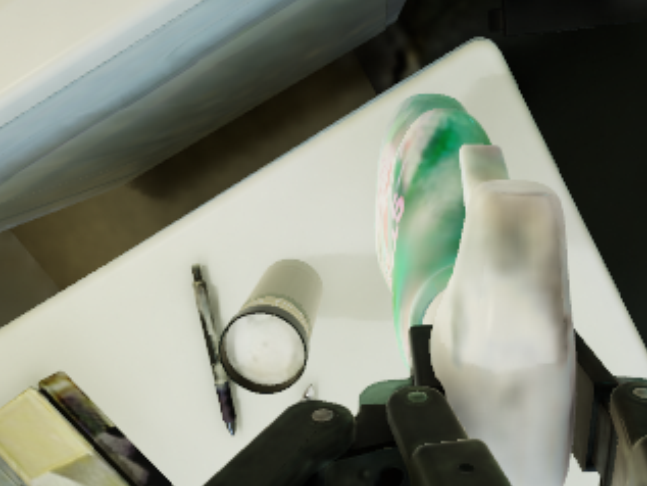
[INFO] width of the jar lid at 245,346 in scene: 5.2 cm
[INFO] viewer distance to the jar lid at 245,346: 36.9 cm
